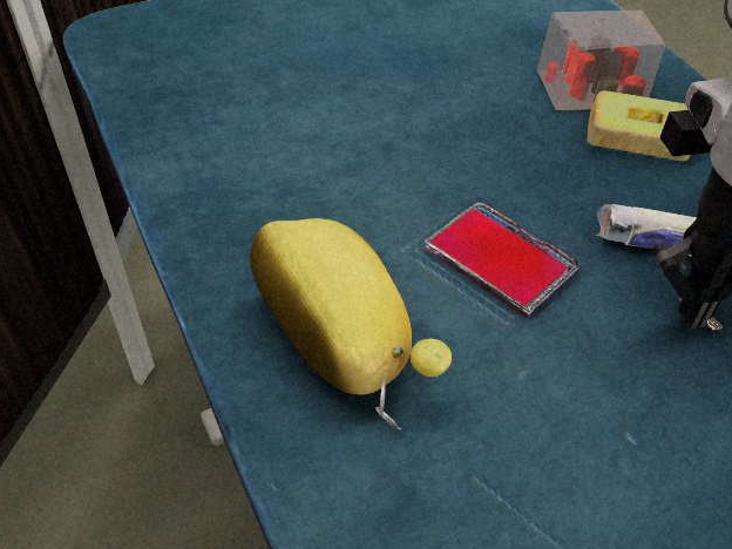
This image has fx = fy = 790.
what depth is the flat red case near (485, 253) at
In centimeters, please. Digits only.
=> 75.6
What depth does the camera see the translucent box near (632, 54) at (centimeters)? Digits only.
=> 88.3
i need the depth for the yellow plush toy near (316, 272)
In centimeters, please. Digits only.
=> 62.3
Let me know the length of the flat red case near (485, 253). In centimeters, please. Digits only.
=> 12.8
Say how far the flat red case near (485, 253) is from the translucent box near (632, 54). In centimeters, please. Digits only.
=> 32.0
